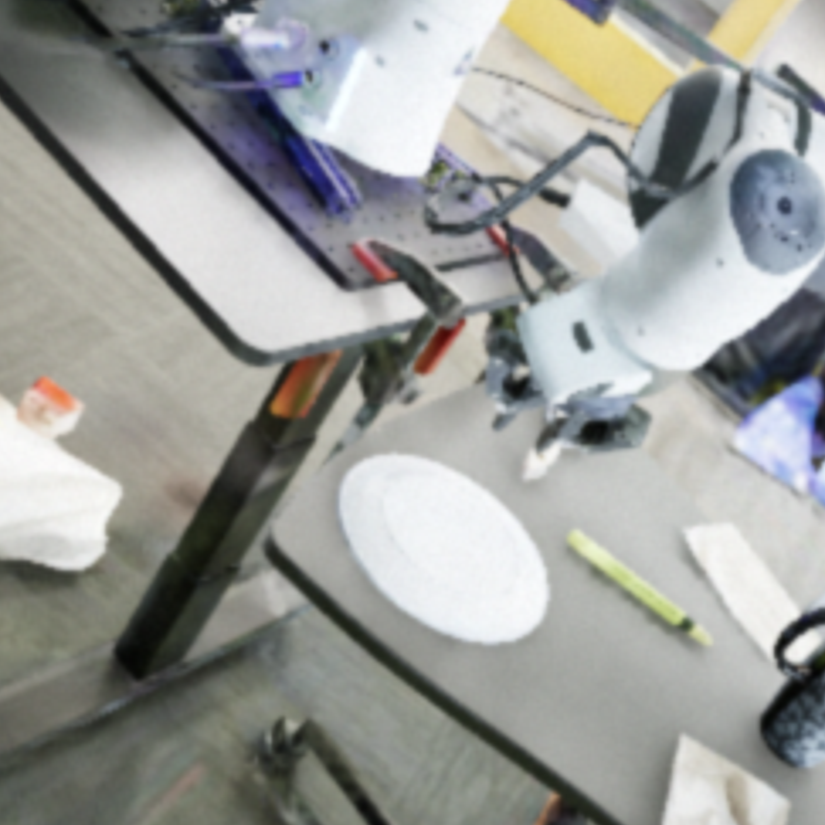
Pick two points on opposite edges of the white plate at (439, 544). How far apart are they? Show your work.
Real size ≈ 18.7 cm
Edges: (359, 465), (526, 631)
Apparent size = √((526 − 359)² + (631 − 465)²) = 235 px
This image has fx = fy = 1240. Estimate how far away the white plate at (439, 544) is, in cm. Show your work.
Distance = focal length × real size / apparent size = 1240 × 18.7 / 235 = 98.7 cm
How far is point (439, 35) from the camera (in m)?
1.033
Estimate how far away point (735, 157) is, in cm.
70.0
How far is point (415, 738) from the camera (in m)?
1.819
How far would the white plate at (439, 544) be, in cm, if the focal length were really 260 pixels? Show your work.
Distance = focal length × real size / apparent size = 260 × 18.7 / 235 = 20.7 cm
